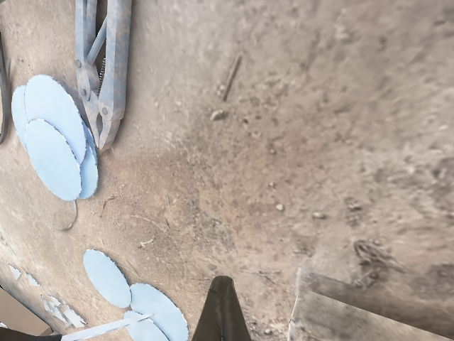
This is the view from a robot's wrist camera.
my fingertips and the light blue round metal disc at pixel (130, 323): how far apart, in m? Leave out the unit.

0.147

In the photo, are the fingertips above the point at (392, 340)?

yes

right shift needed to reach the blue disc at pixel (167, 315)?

no

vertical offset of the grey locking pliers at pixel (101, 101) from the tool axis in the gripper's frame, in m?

up by 0.058

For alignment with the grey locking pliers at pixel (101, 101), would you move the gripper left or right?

left

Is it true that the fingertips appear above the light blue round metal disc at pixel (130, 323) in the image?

yes

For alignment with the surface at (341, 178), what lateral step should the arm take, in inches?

right by 3.3

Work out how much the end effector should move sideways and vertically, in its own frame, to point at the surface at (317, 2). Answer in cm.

right by 5.7 and up by 12.2

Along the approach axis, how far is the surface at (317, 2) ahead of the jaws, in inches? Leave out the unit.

3.7

